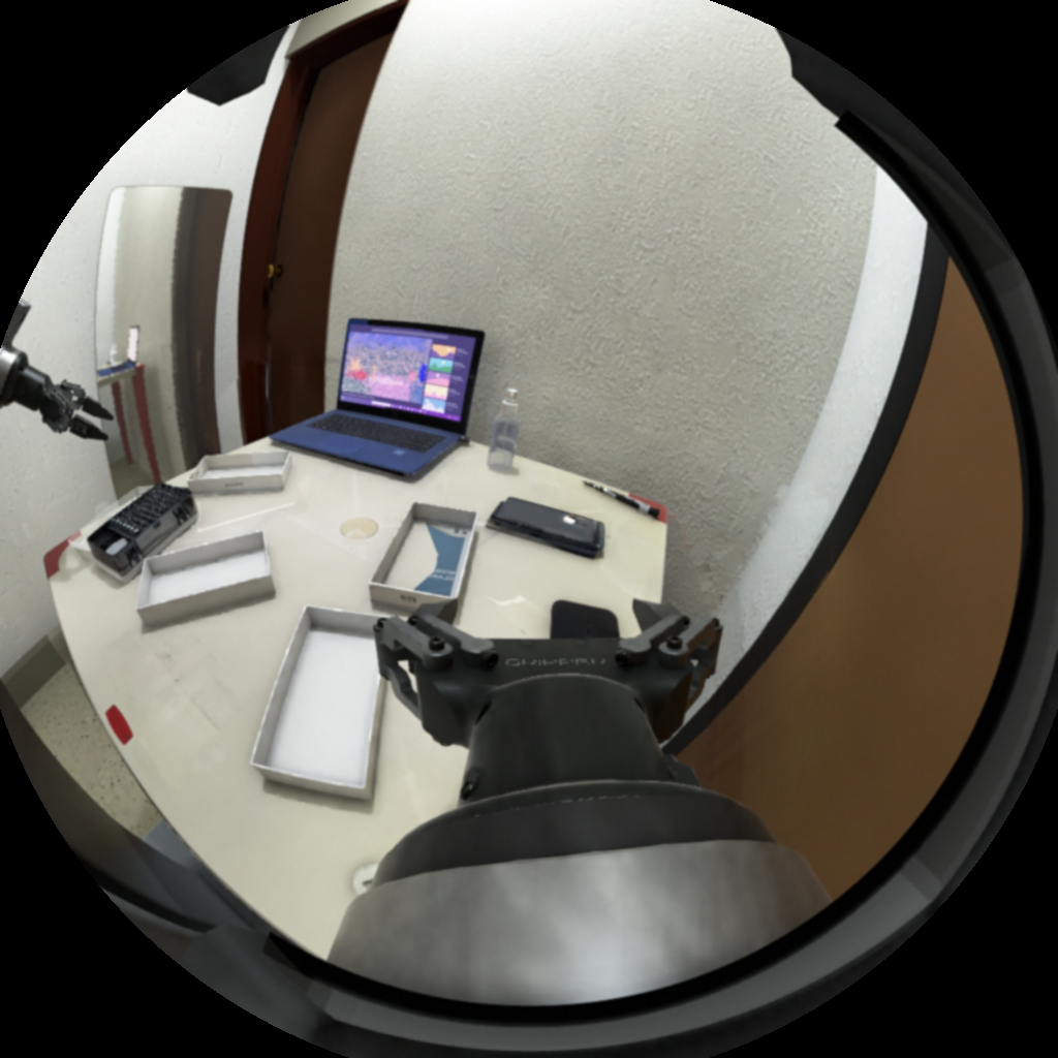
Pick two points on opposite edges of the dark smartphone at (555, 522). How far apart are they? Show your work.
Actual size ≈ 15.2 cm
Edge pixels: (503, 506), (605, 538)
Apparent size = √((605 − 503)² + (538 − 506)²) = 107 px
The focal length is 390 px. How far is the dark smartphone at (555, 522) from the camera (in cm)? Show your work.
Depth = focal length × actual size ÷ apparent size = 390 × 15.2 ÷ 107 = 55.4 cm
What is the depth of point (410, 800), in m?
0.216
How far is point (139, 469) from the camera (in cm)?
87.8
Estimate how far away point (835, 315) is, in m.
0.468
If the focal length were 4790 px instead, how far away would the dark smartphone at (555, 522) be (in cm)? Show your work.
Depth = focal length × actual size ÷ apparent size = 4790 × 15.2 ÷ 107 = 680.4 cm
